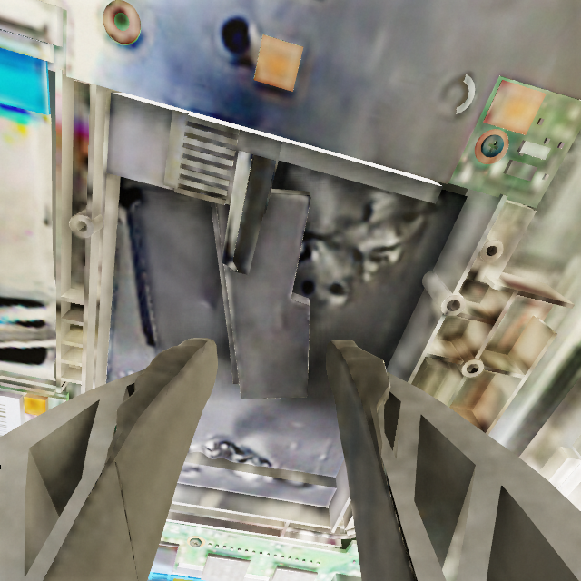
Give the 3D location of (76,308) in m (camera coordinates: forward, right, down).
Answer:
(0.088, -0.048, 0.004)

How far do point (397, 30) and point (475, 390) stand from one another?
8.5 cm

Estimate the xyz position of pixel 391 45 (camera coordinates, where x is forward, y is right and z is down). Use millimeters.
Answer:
(61, 16, -39)

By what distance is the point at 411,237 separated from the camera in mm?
86

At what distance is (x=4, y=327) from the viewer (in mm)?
85

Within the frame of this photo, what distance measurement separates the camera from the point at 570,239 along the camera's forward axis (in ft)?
0.279

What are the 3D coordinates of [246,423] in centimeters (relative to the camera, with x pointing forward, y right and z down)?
(11.2, -1.3, 3.8)

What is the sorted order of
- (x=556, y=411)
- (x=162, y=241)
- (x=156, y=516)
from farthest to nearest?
(x=556, y=411) → (x=162, y=241) → (x=156, y=516)

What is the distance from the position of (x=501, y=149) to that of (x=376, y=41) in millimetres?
28

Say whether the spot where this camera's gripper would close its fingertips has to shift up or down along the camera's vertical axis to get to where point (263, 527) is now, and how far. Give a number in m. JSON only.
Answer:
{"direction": "down", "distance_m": 0.056}

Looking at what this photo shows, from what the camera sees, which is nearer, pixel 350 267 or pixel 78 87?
pixel 78 87

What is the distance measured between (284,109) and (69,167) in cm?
4.2

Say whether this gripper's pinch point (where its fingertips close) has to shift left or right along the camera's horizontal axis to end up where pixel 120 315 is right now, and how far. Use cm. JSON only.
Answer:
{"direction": "left", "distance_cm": 3.6}

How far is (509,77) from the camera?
6.3cm

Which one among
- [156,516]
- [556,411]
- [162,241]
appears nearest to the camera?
[156,516]

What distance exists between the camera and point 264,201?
7.7 cm

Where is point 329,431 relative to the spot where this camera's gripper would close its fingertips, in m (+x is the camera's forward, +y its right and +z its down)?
(0.028, 0.018, 0.023)

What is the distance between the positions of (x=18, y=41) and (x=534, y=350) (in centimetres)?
11.5

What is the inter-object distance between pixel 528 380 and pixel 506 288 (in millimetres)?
43

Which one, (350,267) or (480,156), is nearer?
(480,156)

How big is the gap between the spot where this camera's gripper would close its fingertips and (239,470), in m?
0.047

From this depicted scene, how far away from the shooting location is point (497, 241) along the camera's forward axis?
0.252ft

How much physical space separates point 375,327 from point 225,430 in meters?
0.054

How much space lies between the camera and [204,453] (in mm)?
117

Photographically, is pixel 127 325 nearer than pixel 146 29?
No

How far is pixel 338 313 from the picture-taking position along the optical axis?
0.312 ft

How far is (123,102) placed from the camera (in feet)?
0.225
